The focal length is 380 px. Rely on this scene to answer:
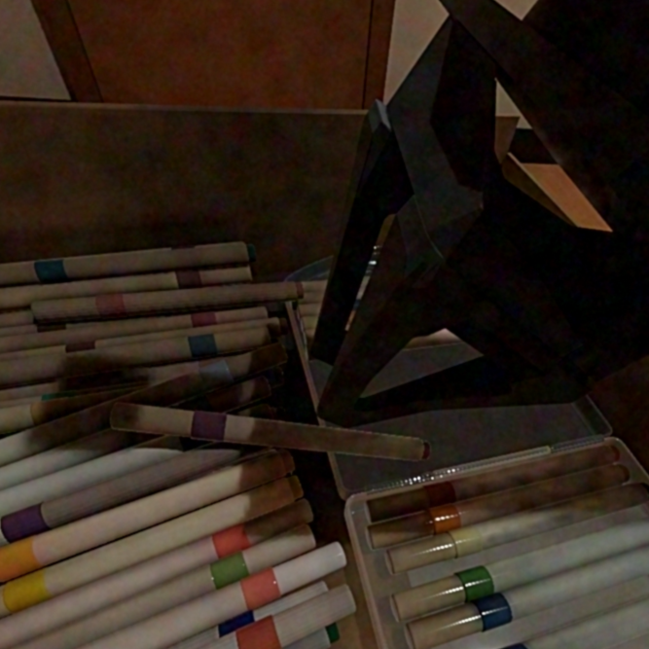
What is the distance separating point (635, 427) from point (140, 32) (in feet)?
5.29

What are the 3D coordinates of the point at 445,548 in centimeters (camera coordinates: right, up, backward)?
(4.7, -8.8, -12.4)

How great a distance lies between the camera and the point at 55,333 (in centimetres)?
19.5

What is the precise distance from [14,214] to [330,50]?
1.46 m

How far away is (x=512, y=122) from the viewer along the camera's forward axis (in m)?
0.25

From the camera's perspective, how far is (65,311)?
20.0cm

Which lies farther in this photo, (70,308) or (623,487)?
(70,308)

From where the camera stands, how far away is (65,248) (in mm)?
232

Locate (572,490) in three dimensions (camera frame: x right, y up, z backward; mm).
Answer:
(110, -76, -143)

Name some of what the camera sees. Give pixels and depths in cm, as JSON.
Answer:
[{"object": "marker", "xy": [226, 426], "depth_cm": 14.3}]

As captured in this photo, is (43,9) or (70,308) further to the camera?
(43,9)

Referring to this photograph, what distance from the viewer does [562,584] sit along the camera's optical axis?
11.3 cm

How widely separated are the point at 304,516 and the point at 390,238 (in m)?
0.11

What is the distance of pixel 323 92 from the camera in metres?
1.52

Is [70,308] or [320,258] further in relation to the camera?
[320,258]

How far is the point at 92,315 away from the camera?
0.20 metres

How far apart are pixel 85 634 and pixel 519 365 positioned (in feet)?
0.51

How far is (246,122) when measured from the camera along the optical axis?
0.22m
